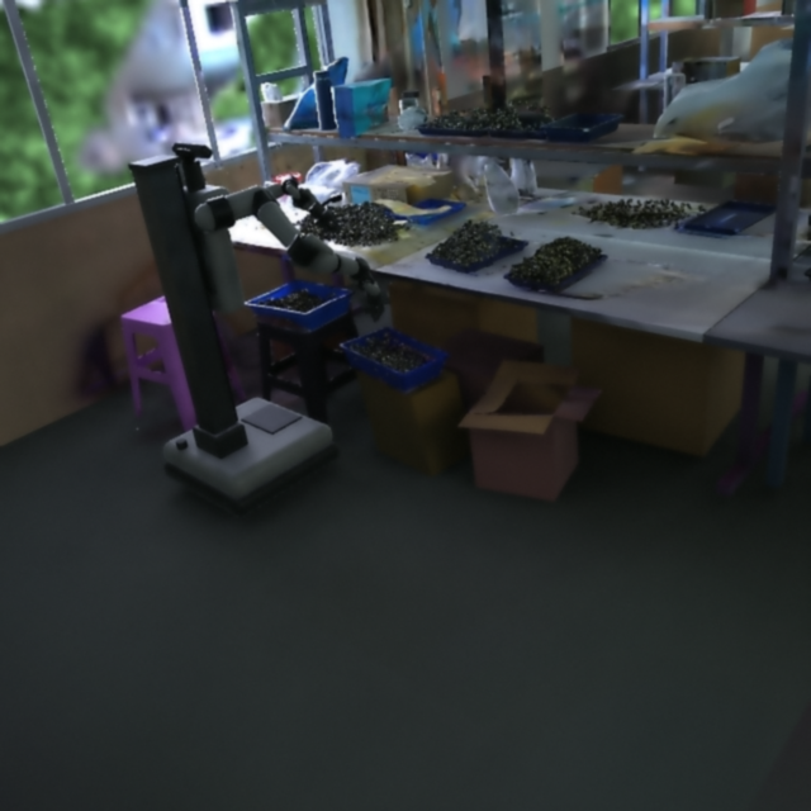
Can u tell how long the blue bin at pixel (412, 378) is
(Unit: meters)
0.36 m
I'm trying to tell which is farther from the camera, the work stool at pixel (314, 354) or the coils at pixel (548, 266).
the work stool
